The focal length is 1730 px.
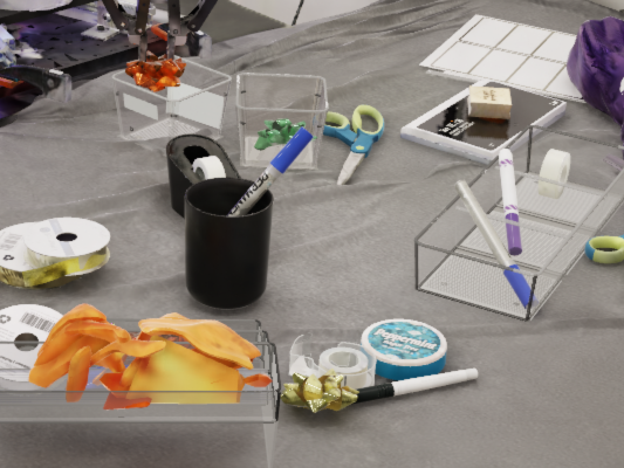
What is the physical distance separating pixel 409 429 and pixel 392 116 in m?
0.671

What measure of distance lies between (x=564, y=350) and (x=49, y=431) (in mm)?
486

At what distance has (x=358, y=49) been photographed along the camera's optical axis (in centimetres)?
225.8

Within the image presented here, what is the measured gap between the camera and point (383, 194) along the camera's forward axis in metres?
1.880

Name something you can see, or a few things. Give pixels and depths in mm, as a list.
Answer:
- black mug (225, 248): 1598 mm
- crumpled orange cloth (62, 353): 1360 mm
- purple umbrella (618, 53): 2092 mm
- orange bow (164, 69): 1811 mm
- gold bow (317, 390): 1474 mm
- white ribbon spool (86, 241): 1657 mm

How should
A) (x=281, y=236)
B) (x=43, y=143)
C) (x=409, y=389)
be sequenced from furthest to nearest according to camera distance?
(x=43, y=143), (x=281, y=236), (x=409, y=389)

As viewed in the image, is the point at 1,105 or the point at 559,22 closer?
the point at 1,105

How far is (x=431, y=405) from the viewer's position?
1515mm

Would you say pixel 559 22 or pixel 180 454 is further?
pixel 559 22

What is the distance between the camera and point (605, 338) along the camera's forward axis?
1.634 meters

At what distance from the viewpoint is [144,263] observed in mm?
1709

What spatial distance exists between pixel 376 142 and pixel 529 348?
0.464m

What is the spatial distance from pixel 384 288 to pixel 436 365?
0.165 meters

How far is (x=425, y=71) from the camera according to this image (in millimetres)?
2204

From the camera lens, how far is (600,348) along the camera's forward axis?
1618 millimetres

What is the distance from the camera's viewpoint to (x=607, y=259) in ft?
5.775

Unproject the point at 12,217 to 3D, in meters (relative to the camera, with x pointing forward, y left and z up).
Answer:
(1.784, 0.308, 0.017)

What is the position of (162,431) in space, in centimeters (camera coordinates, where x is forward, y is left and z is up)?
(145.6, 12.6, -16.6)
